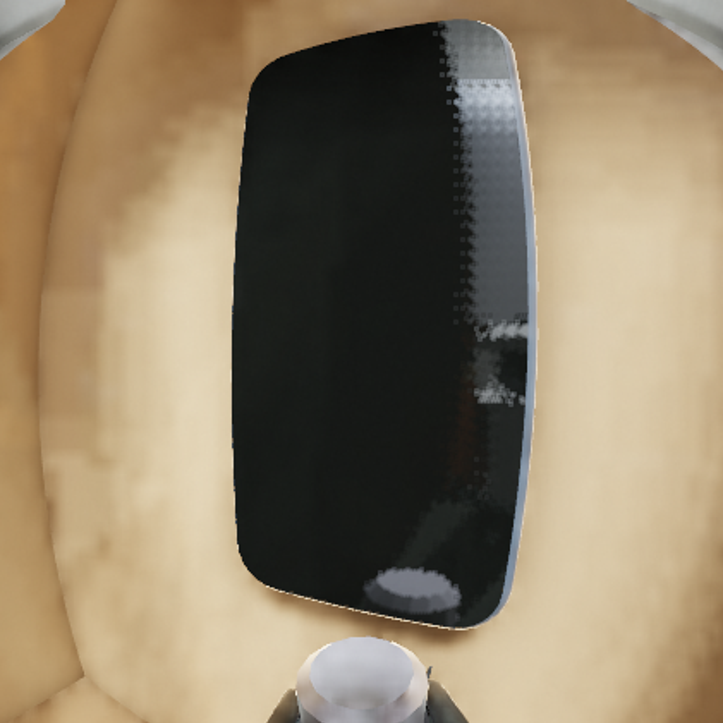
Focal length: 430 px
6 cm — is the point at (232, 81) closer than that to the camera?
nope
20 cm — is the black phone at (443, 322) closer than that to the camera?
yep
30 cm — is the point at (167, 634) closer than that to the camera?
yep
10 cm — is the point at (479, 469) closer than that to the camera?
yep
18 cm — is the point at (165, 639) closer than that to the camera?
yep
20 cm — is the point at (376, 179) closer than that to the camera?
yep
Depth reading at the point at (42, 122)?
around 13.7 cm
